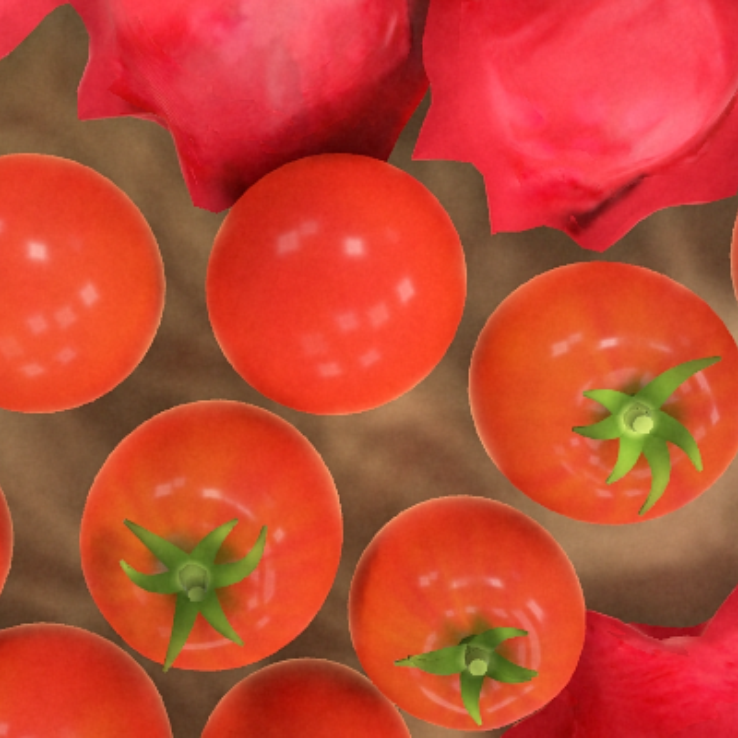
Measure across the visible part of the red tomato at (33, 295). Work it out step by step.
Physical span ≈ 5.9 cm
Edges: (33, 153), (33, 412)
Apparent span = 412 - 153 = 259 px
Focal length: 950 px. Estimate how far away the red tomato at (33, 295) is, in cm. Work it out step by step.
Depth = focal length × physical span / apparent span = 950 × 5.9 / 259 = 21.6 cm
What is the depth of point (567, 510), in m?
0.212
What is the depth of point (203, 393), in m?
0.263
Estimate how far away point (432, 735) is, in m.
0.273
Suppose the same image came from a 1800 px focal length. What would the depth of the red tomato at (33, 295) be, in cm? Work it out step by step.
Depth = focal length × physical span / apparent span = 1800 × 5.9 / 259 = 41.0 cm
